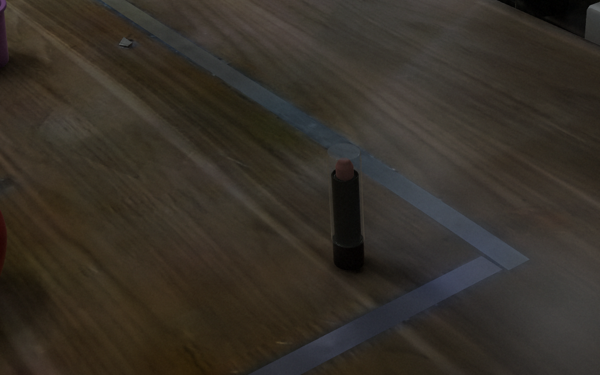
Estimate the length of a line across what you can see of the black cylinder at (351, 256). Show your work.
Actual size ≈ 1.8 cm
Edge pixels: (333, 256), (364, 256)
Size in the image = 364 - 333 = 31 px
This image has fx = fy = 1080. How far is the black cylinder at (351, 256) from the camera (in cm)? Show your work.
Depth = focal length · actual size / size in the image = 1080 · 1.8 / 31 = 62.7 cm
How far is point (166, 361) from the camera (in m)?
0.581
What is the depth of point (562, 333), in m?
0.583
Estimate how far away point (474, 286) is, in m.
0.621
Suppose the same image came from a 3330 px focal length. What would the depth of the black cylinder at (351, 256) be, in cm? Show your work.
Depth = focal length · actual size / size in the image = 3330 · 1.8 / 31 = 193.4 cm
